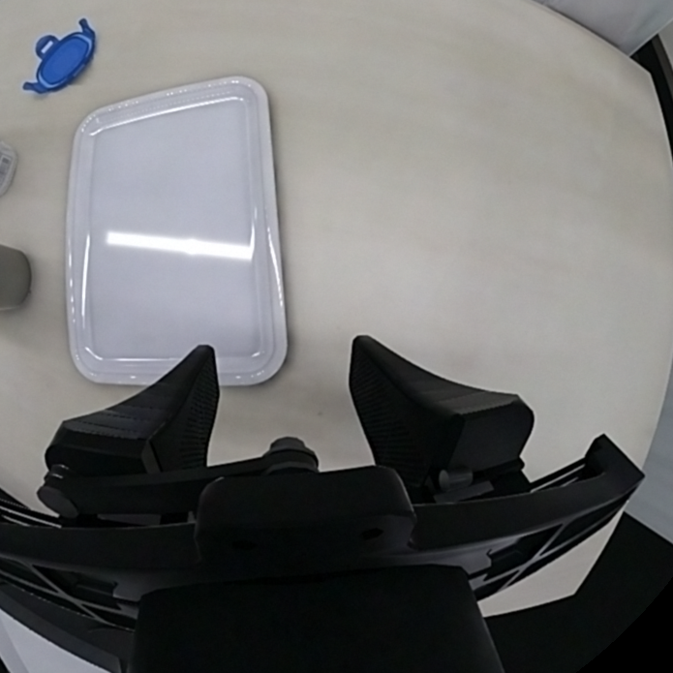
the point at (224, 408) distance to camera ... 10.3 in
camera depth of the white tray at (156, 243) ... 9.5 in
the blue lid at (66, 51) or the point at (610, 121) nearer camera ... the blue lid at (66, 51)
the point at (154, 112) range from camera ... 8.9 in
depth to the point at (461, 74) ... 9.7 in
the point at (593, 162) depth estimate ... 10.5 in
